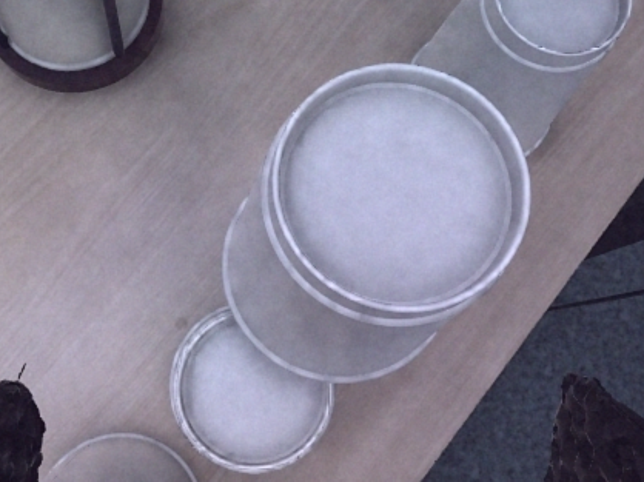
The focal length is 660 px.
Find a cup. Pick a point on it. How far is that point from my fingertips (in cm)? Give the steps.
Where the fingertips would meet: at (291, 407), depth ~ 9.9 cm
Cup: at (341, 188), depth ~ 15.5 cm
Ahead = object depth - fingertip depth = 15.5 - 9.9 = 5.6 cm
Right of the fingertips ~ 1.5 cm
Down from the fingertips ~ -3.7 cm
Straight-line distance = sqrt(ahead**2 + right**2 + down**2) = sqrt(5.6**2 + 1.5**2 + (-3.7)**2) = 6.9 cm
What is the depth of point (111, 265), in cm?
36.6
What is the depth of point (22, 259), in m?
0.367
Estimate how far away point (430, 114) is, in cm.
15.9
